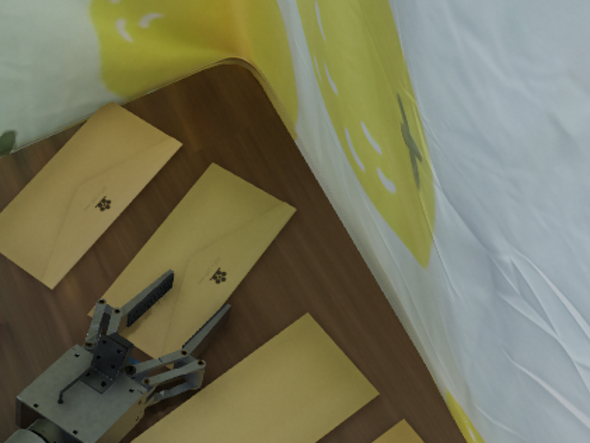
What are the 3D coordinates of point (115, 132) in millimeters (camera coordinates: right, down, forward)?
(-194, -96, 1206)

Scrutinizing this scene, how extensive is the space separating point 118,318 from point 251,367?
136 millimetres

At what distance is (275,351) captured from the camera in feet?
3.507

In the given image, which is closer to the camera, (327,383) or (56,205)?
(327,383)

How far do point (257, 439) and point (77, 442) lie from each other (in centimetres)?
18.3

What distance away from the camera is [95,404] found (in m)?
0.945

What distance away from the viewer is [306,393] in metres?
1.046

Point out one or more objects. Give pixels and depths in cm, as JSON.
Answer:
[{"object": "tan envelope", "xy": [212, 424], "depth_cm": 103.6}]

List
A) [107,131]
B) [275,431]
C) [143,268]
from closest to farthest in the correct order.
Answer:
[275,431], [143,268], [107,131]

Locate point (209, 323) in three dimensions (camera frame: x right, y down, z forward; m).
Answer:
(-0.081, 0.096, 1.054)

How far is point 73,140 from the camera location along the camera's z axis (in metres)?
1.204

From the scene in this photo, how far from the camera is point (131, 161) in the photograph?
118.4 cm

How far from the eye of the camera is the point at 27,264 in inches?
44.58

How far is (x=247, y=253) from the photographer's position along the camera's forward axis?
3.684 ft

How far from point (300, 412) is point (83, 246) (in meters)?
0.288

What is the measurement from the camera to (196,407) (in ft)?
3.429

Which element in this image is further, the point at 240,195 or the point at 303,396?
the point at 240,195

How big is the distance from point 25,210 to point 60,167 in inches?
2.44
